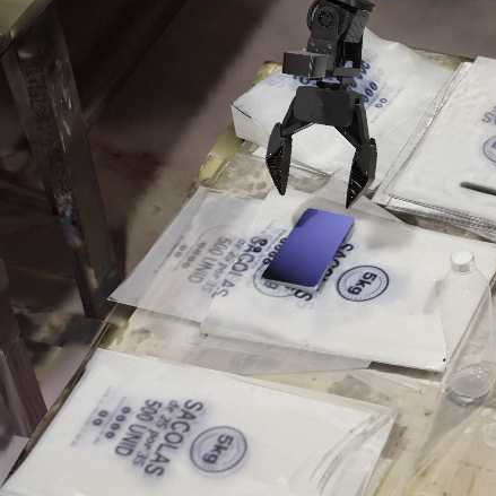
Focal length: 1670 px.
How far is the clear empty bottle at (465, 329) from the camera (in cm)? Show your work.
Actual size ≈ 6.1 cm
Edges: (443, 332), (493, 327)
Size in pixels = √((493 - 443)² + (332 - 327)²) = 50 px
Depth = focal length × actual size / size in pixels = 1670 × 6.1 / 50 = 203.7 cm
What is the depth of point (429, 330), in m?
2.137
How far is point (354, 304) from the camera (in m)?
2.194
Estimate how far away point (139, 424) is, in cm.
202.3
